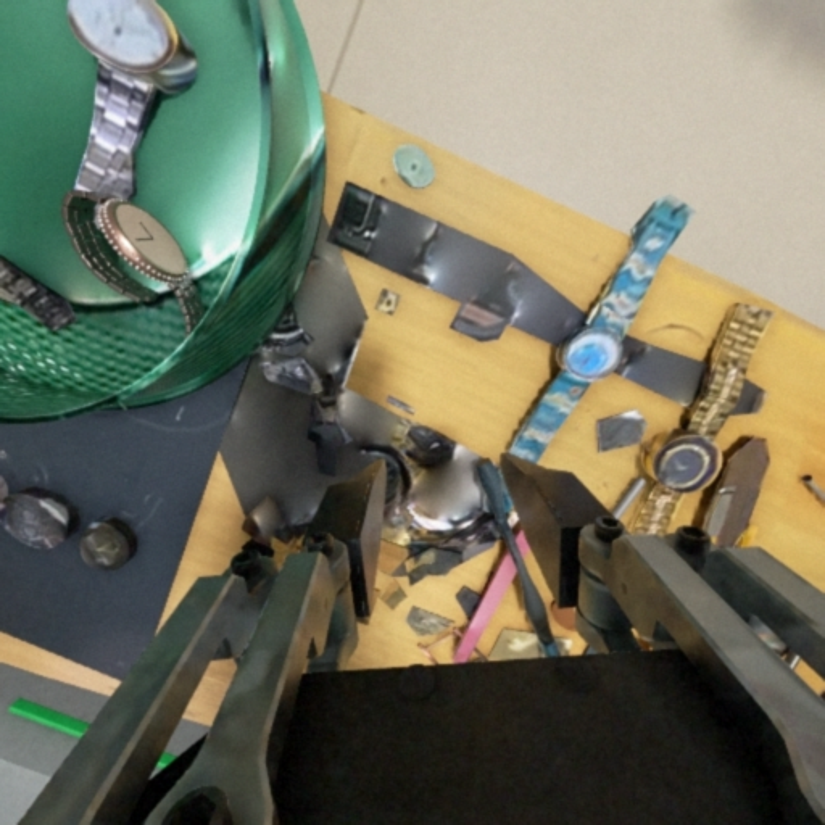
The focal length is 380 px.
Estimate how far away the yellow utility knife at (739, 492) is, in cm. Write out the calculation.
True size: about 2.6 cm
Edge pixels: (715, 486), (758, 497)
Size in the image = sqrt((758 - 715)^2 + (497 - 486)^2) = 44 px
Depth = focal length * true size / size in the image = 380 * 2.6 / 44 = 22.5 cm
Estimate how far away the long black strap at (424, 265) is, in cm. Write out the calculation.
True size: about 13.5 cm
Edge pixels: (332, 225), (572, 331)
Size in the image = sqrt((572 - 332)^2 + (331 - 225)^2) = 262 px
Depth = focal length * true size / size in the image = 380 * 13.5 / 262 = 19.6 cm
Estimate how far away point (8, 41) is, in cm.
17.4
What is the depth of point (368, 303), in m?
0.20
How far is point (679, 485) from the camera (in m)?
0.21
